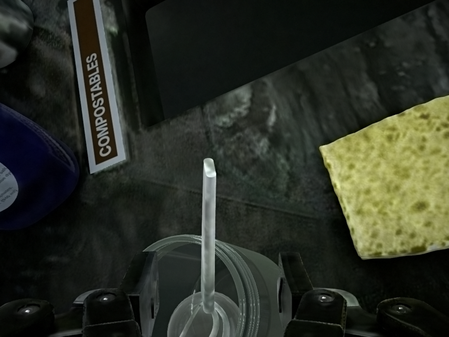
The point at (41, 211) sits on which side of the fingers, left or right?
left
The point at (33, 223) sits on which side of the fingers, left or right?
left
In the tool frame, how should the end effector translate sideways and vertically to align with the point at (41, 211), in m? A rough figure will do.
left 0.14 meters; down 0.03 meters
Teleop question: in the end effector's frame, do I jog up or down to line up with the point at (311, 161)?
up
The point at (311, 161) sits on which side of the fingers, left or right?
right
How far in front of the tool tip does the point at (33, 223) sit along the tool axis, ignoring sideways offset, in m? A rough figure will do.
~0.21 meters
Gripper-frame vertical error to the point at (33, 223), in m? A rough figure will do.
down 0.04 meters
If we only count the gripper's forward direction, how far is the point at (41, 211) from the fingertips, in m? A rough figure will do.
~0.20 meters
